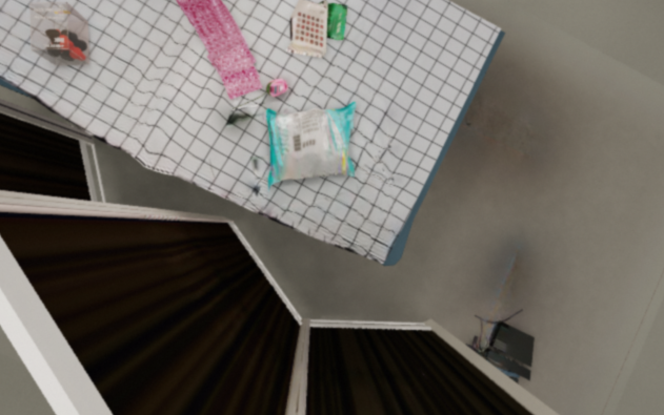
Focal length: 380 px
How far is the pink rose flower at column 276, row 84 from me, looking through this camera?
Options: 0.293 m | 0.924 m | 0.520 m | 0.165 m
0.924 m

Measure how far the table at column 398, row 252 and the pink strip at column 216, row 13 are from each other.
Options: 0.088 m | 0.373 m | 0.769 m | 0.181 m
0.769 m

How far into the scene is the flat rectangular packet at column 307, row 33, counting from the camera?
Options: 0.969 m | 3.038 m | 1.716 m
0.969 m

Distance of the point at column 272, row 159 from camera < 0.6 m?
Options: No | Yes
No

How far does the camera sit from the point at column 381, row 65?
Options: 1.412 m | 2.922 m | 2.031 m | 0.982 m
0.982 m

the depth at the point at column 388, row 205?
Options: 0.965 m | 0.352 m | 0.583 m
0.965 m

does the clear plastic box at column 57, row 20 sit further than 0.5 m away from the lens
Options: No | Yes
Yes

